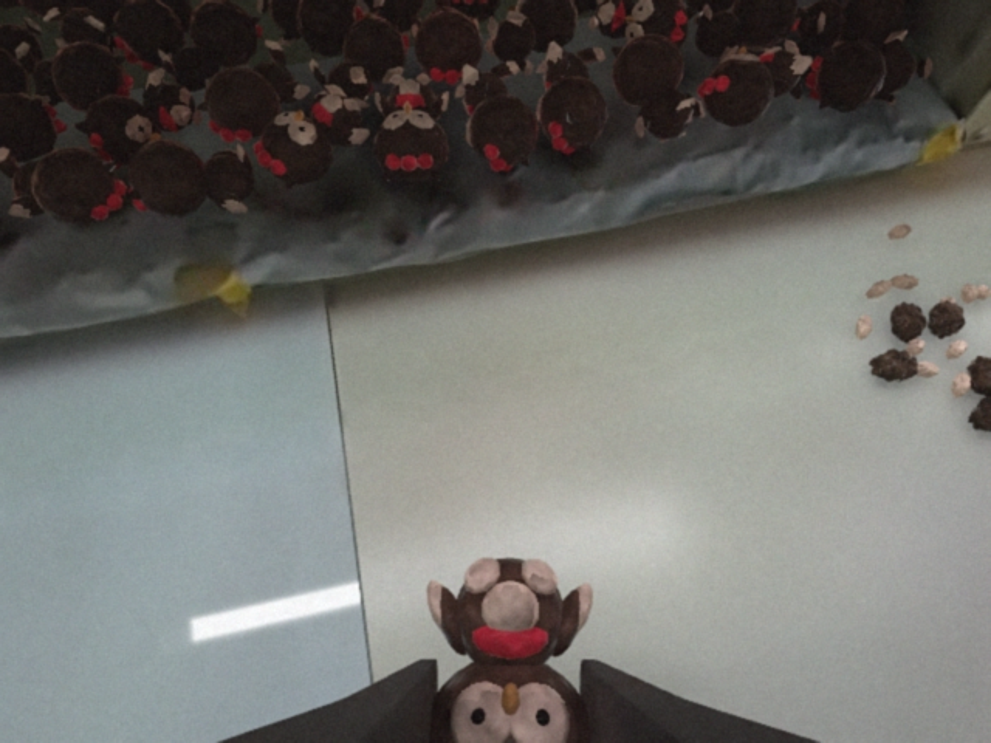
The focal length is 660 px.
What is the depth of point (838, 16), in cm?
23.8
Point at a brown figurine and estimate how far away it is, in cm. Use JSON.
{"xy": [511, 655], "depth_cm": 9.3}
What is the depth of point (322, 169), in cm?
21.4
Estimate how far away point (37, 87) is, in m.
0.23
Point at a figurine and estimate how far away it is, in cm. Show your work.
Position in the image: (497, 141)
Opposite edges: (487, 71), (510, 168)
Apparent span = √((510 - 487)² + (168 - 71)²) = 100 px
Physical span ≈ 3.3 cm
Distance = focal length × physical span / apparent span = 660 × 3.3 / 100 = 21.8 cm
